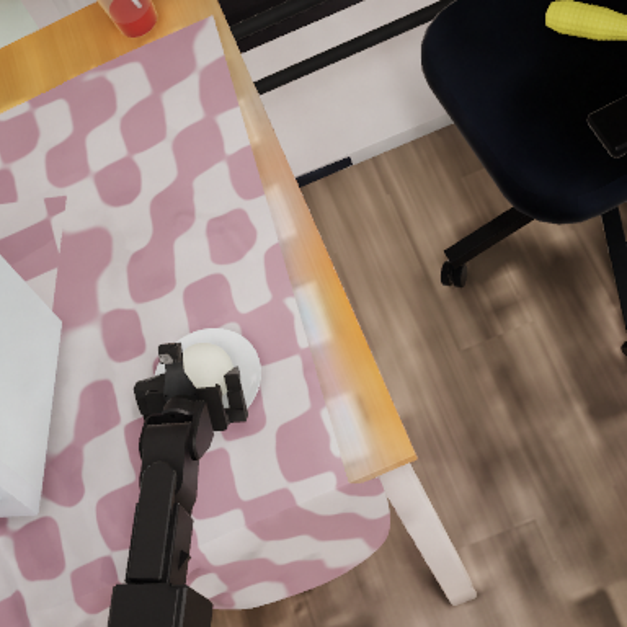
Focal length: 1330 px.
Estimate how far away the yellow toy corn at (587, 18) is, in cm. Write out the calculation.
True size ≈ 5.3 cm
Opposite edges: (584, 37), (590, 4)
Size in the image = √((590 − 584)² + (37 − 4)²) = 34 px
Distance from the camera = focal length × true size / size in the image = 1330 × 5.3 / 34 = 207.3 cm
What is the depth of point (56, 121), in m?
2.178
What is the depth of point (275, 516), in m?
1.745
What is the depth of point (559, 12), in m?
2.188
